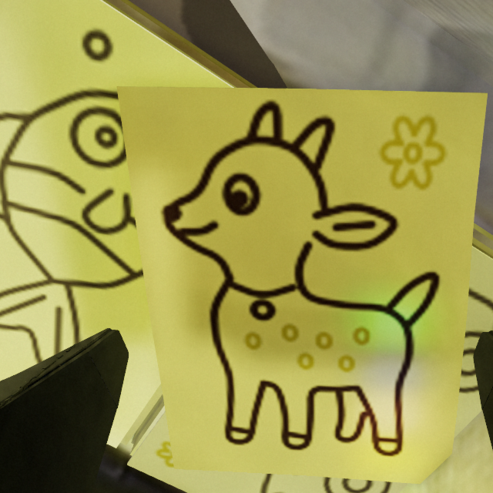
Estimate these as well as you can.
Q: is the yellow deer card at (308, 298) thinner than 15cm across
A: yes
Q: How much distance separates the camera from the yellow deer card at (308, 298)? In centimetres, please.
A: 15.8cm
